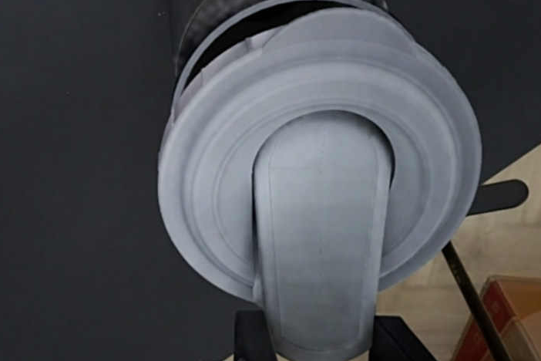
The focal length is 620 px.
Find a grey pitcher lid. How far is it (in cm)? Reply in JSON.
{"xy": [324, 182], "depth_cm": 16.1}
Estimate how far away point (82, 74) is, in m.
0.43
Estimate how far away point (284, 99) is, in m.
0.15
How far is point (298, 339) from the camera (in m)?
0.17
